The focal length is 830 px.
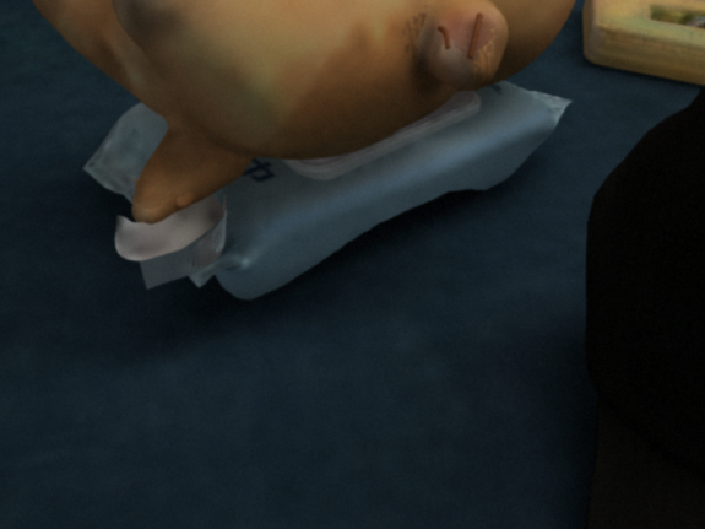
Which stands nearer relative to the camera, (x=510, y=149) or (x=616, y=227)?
(x=616, y=227)

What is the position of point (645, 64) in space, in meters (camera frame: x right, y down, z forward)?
(0.166, -0.113, 0.472)

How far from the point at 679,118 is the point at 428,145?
4.16 inches

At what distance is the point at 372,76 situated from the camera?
0.802 ft

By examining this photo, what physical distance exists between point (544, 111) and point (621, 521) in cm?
19.4

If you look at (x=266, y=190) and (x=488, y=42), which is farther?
(x=266, y=190)

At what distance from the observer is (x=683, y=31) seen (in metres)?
0.47

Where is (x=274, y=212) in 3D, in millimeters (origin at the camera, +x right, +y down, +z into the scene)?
(-27, -18, 284)

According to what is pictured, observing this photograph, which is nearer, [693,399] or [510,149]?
[693,399]

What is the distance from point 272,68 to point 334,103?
0.02m

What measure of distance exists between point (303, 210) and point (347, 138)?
3.7 cm

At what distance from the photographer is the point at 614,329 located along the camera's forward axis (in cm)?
24.1

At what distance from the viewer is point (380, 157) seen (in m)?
0.31

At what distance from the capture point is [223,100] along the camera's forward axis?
0.23 meters

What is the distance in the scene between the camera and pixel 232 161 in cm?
26.5

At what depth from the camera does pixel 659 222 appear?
22.7 cm

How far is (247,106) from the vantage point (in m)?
0.23

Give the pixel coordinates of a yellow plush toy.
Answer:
[210, 14]
